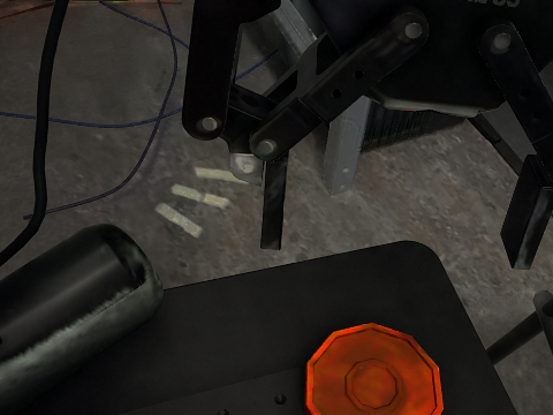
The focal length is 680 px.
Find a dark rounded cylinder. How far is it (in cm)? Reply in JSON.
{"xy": [36, 326], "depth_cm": 26.6}
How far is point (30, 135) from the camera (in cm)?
134.7
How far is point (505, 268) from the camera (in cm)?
132.9
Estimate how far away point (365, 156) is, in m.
1.461
